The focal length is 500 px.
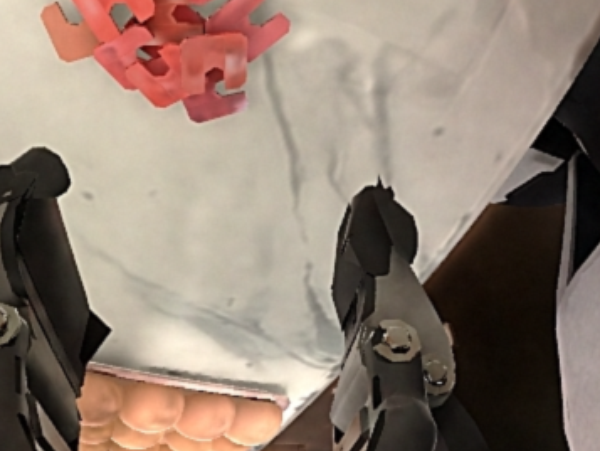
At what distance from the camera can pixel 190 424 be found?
32.7 centimetres

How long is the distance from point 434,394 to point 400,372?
0.013 m

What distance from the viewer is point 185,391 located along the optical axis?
33.9 centimetres

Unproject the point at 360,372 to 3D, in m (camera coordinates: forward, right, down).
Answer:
(0.087, 0.012, 0.026)

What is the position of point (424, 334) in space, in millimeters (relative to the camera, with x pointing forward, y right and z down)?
(96, 25, 21)

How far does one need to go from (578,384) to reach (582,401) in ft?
0.034

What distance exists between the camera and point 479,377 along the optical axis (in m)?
1.198

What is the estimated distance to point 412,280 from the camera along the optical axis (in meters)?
0.106

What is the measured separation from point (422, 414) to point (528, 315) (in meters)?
1.168

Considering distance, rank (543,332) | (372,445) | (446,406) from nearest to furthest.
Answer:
(372,445), (446,406), (543,332)

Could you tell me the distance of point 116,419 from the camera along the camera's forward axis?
0.338m

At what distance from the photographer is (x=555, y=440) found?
0.920 m

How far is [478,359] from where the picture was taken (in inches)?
48.09

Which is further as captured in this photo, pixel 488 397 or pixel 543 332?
pixel 488 397

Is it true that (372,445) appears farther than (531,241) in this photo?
No

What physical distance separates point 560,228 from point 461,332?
41.4cm

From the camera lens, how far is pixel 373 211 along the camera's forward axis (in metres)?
0.118

